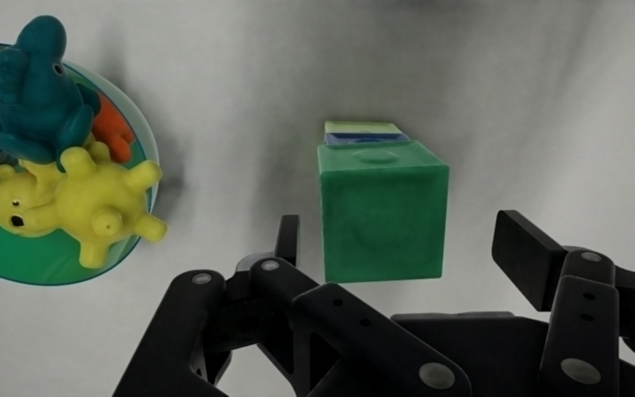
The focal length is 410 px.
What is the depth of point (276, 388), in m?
0.42
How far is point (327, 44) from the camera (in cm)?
30.1
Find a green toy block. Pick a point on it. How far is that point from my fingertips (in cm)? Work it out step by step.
Where the fingertips would meet: pixel (392, 222), depth: about 17.2 cm
Green toy block: pixel (391, 198), depth: about 17.3 cm
Ahead = object depth - fingertip depth = 17.3 - 17.2 = 0.1 cm
Right of the fingertips: about 0.0 cm
Down from the fingertips: about -1.0 cm
Distance = sqrt(ahead^2 + right^2 + down^2) = sqrt(0.1^2 + 0.0^2 + (-1.0)^2) = 1.0 cm
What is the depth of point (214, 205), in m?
0.34
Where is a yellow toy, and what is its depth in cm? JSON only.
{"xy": [111, 195], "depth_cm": 22.4}
